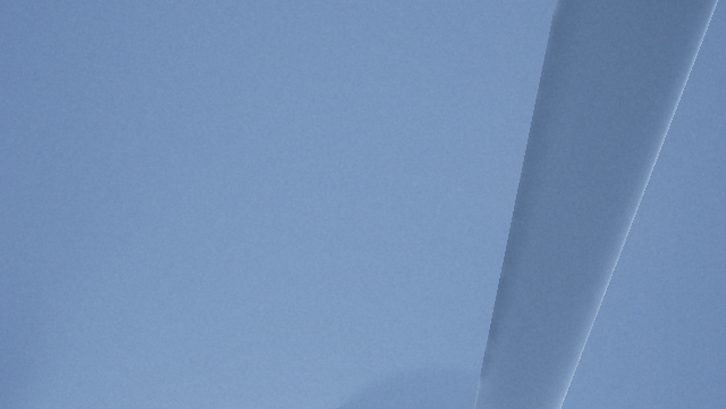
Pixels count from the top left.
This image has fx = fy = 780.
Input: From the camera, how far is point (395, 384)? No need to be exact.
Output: Around 0.12 metres.
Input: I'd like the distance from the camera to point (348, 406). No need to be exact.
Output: Around 0.12 metres.
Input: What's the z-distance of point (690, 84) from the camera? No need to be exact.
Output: Around 0.07 metres.
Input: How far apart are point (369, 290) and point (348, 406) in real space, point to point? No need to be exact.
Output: Around 0.03 metres.
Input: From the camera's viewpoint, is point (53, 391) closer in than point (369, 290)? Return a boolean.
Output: True
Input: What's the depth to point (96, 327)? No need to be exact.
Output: Around 0.07 metres.
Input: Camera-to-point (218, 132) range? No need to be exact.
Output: Around 0.07 metres.
